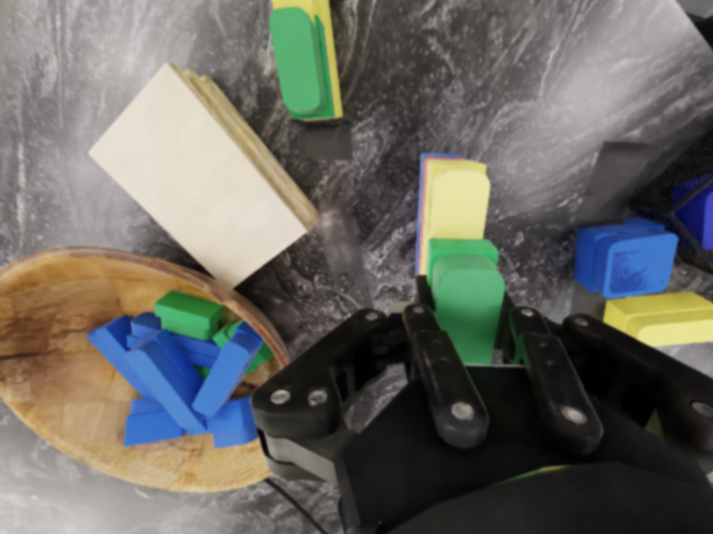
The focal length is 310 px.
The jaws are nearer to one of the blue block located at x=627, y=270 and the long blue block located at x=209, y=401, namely the blue block.
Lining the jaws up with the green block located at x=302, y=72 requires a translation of 0.103 m left and 0.118 m up.
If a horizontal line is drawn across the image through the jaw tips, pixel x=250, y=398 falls below it.
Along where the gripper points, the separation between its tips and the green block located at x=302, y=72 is 0.111 m.
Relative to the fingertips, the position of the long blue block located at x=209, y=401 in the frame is lower.
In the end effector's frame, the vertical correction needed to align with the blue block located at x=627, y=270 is 0.038 m down.
